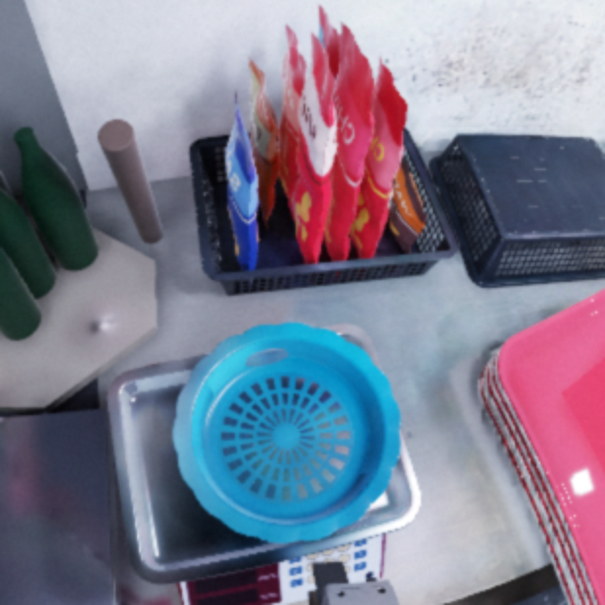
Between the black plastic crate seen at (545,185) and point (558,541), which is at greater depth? the black plastic crate seen at (545,185)
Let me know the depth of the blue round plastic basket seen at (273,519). approximately 49.5 cm
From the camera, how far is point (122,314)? approximately 77.9 cm
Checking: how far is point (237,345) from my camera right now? approximately 55.8 cm
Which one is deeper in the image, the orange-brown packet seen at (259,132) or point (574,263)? point (574,263)
